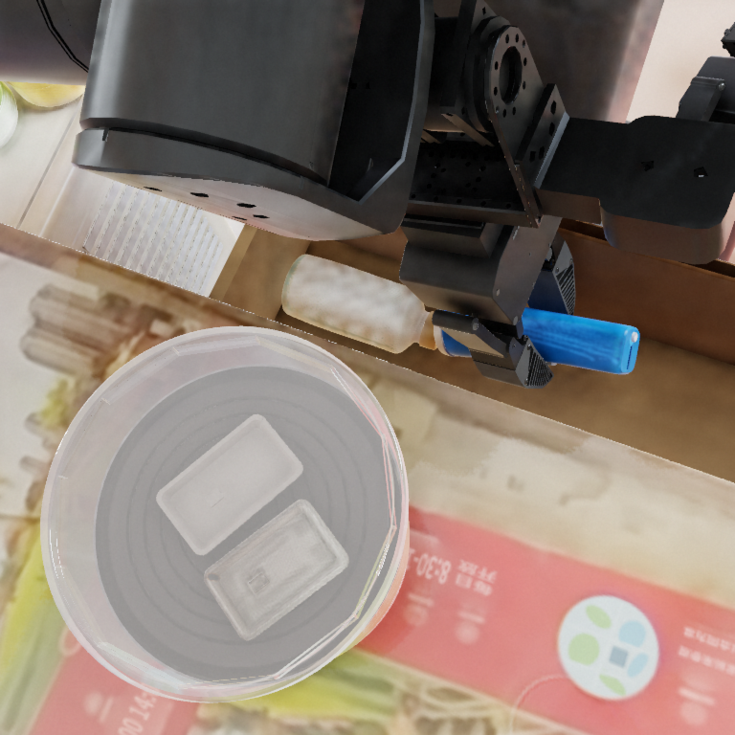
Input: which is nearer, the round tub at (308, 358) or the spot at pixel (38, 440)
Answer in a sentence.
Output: Between the round tub at (308, 358) and the spot at pixel (38, 440), the one closer to the camera is the round tub at (308, 358).
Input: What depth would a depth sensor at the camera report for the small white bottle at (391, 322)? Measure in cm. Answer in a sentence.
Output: Relative to the camera, the small white bottle at (391, 322) sits at a depth of 55.4 centimeters.
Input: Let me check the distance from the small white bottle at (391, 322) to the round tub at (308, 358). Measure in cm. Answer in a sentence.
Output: The straight-line distance between the small white bottle at (391, 322) and the round tub at (308, 358) is 26.5 centimeters.
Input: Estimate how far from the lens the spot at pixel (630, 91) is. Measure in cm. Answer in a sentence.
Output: From the viewpoint of this photo, the spot at pixel (630, 91) is 50.4 centimeters away.
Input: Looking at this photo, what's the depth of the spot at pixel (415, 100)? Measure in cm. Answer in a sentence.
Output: The distance from the camera to the spot at pixel (415, 100) is 26.5 centimeters.
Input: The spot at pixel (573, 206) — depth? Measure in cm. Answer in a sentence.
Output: From the lens, the spot at pixel (573, 206) is about 31.7 centimeters away.
